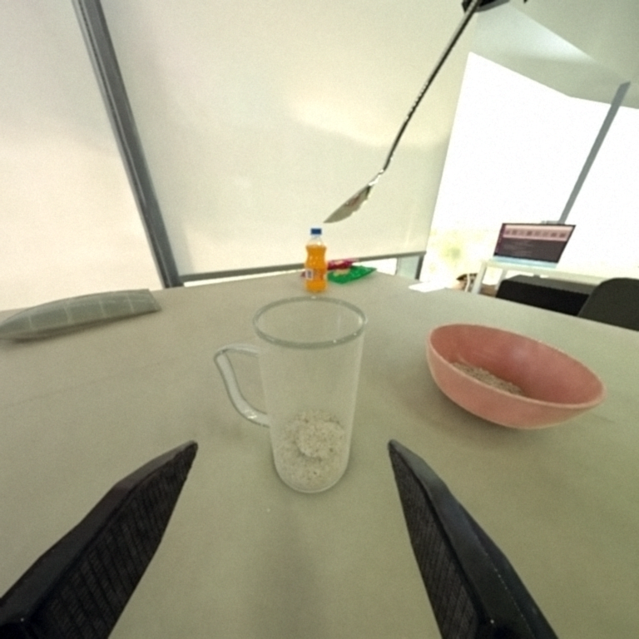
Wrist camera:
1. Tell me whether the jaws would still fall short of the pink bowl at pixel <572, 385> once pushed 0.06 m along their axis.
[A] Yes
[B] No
[A] Yes
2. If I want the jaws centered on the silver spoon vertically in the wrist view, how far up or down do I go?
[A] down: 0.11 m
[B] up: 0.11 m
[B] up: 0.11 m
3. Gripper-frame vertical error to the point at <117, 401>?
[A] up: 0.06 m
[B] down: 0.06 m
[B] down: 0.06 m
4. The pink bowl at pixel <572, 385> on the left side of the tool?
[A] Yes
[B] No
[B] No
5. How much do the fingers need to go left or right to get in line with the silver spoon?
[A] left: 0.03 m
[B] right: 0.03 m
[B] right: 0.03 m
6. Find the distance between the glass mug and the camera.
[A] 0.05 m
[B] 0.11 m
[B] 0.11 m
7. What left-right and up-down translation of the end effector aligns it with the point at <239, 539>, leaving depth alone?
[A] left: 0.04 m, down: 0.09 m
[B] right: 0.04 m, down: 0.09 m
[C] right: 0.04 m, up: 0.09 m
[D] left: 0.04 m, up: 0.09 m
[A] left: 0.04 m, down: 0.09 m
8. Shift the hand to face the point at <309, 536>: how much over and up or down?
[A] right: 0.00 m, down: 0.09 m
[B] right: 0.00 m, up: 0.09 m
[A] right: 0.00 m, down: 0.09 m
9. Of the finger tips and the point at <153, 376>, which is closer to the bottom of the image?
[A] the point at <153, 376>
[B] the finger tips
[B] the finger tips
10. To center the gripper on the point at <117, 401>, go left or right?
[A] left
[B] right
[A] left
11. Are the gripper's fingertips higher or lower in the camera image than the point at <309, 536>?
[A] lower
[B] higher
[B] higher
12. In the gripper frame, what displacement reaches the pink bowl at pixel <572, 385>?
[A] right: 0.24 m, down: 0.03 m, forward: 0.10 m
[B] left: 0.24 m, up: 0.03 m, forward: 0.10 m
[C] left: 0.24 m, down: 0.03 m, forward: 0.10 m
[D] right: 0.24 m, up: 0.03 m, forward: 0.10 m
[A] right: 0.24 m, down: 0.03 m, forward: 0.10 m
